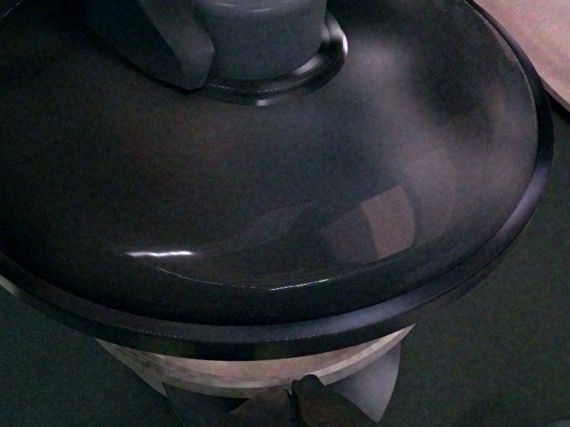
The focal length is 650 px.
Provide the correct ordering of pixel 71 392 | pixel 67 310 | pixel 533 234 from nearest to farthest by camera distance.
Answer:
pixel 67 310 < pixel 71 392 < pixel 533 234

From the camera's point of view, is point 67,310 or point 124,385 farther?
point 124,385

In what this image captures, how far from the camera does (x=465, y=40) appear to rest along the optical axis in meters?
0.124

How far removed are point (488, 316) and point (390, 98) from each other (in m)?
0.134

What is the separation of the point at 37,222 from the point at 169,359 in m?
0.122

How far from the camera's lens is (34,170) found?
10.2cm

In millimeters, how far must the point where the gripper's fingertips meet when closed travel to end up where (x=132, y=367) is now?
42

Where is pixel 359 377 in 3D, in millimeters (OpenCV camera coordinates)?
(19, 41, 161)

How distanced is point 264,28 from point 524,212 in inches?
2.03

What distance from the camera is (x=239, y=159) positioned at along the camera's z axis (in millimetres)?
102

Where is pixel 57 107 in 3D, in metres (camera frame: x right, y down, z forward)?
(-0.039, -0.018, 0.110)

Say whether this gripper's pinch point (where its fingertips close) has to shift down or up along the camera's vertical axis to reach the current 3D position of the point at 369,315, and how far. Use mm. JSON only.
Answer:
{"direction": "up", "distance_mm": 26}

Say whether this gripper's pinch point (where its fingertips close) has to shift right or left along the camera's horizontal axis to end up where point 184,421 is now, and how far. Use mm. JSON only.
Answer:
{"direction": "left", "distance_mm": 25}

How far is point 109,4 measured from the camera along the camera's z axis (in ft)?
0.316

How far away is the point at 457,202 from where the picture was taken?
10.0 cm

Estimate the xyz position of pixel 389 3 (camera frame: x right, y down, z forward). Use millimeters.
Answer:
(21, -42, 130)

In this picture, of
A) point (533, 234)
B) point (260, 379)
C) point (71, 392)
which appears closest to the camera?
point (260, 379)

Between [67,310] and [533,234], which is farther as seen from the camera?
[533,234]

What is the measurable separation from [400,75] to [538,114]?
29mm

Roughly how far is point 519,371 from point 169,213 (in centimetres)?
15.8

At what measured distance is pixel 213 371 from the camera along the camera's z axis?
0.208 m

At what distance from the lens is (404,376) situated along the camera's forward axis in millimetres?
211

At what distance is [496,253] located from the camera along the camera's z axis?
100mm

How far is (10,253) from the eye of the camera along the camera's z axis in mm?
98

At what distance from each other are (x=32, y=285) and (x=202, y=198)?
0.092 ft

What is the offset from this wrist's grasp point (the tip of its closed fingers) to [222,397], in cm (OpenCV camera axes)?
(-1.6, 0.4, 1.0)

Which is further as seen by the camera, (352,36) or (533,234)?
(533,234)
